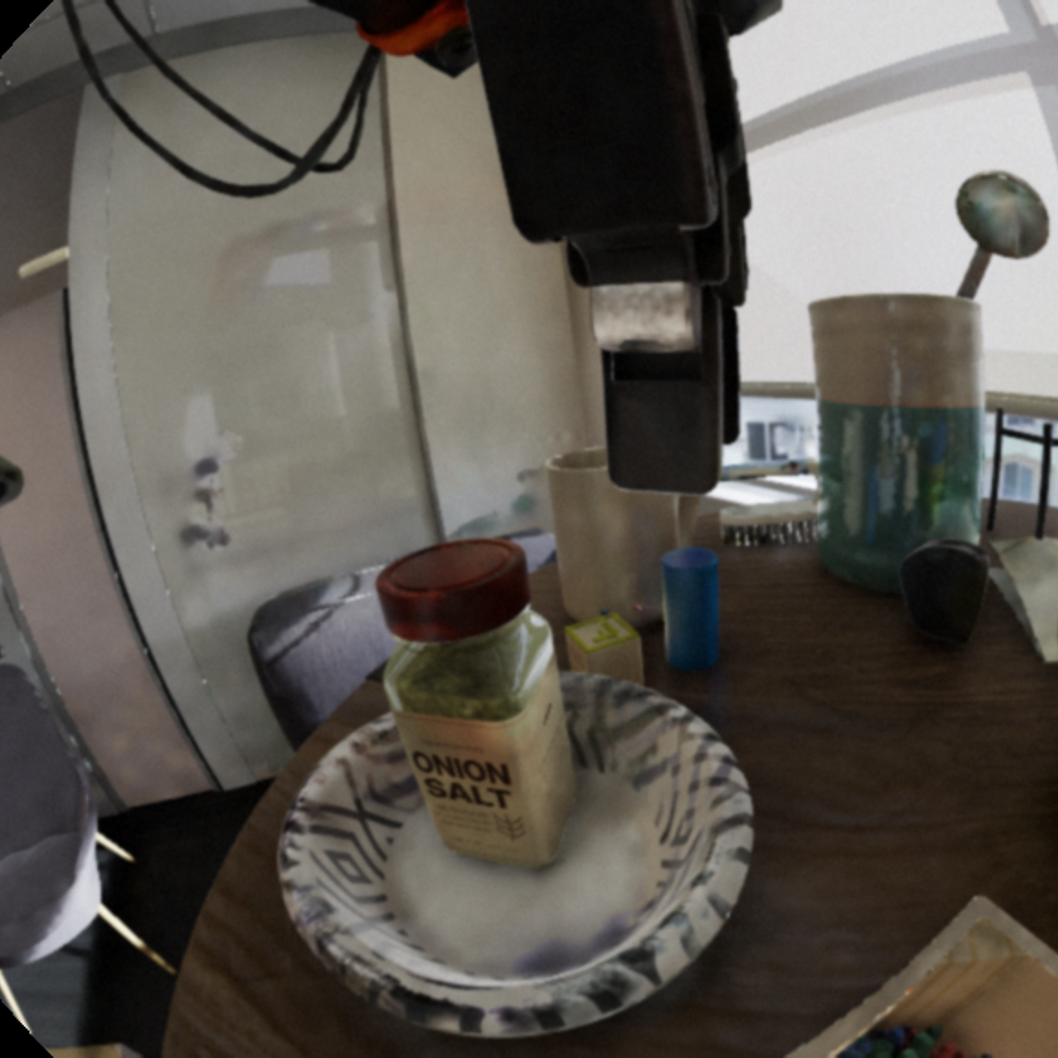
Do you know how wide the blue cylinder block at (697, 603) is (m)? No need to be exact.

Just about 0.03 m.

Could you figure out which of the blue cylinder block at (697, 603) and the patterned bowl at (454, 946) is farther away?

Probably the blue cylinder block.

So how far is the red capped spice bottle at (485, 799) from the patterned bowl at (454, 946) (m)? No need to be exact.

Looks like 0.05 m.

